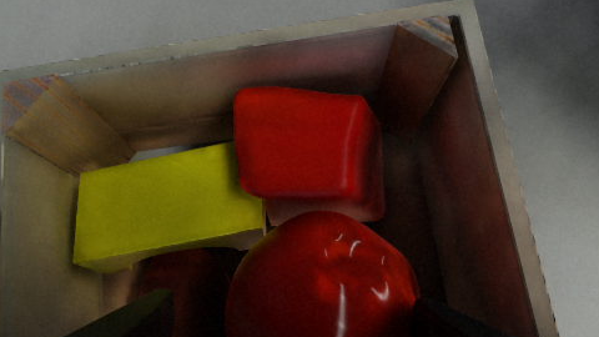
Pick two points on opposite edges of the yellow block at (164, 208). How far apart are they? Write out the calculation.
True size ≈ 3.1 cm
Edges: (155, 157), (172, 251)
Size in pixels = √((172 - 155)² + (251 - 157)²) = 96 px
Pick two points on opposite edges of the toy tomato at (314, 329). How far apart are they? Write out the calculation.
True size ≈ 4.9 cm
Edges: (225, 329), (410, 329)
Size in pixels = 410 - 225 = 185 px
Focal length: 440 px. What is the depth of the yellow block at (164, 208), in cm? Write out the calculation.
Distance = focal length · true size / size in pixels = 440 · 3.1 / 96 = 14.2 cm
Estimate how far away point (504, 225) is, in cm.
10.2
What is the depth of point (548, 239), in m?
0.158
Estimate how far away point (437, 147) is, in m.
0.142
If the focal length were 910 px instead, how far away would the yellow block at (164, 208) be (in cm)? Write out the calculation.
Distance = focal length · true size / size in pixels = 910 · 3.1 / 96 = 29.4 cm
